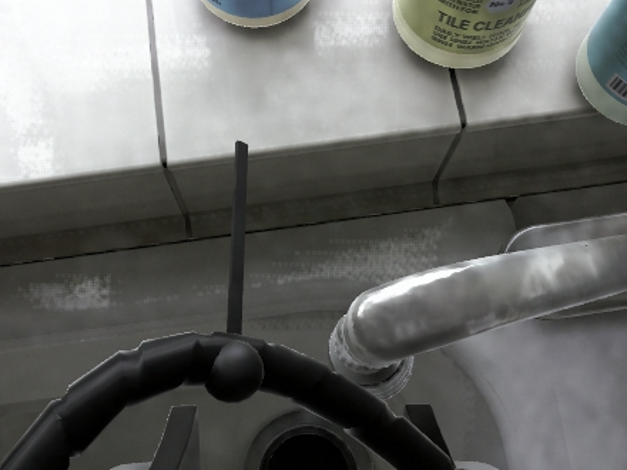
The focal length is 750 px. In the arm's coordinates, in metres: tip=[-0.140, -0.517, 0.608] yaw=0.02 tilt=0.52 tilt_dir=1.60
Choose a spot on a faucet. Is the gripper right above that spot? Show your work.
Faucet: at (394, 315)
Going straight down, the gripper lands at: (293, 451)
Offset right in the image ≈ 0.031 m
Offset up in the image ≈ 0.037 m
Image right, in the arm's axes = (cos(yaw), sin(yaw)) = (cos(0.02), sin(0.02)) = (1.000, 0.020)
Image up, in the arm's axes = (-sin(yaw), cos(yaw)) = (-0.020, 1.000)
Move = offset right × image right + offset up × image up = 0.031 × (1.000, 0.020) + 0.037 × (-0.020, 1.000) = (0.030, 0.038) m
New position = tip + move = (-0.140, -0.517) + (0.030, 0.038) = (-0.110, -0.479) m
Distance to move = √(0.030² + 0.038²) = 0.048 m
Lined up (within 0.02 m)? 0.048 ≥ 0.02, so no
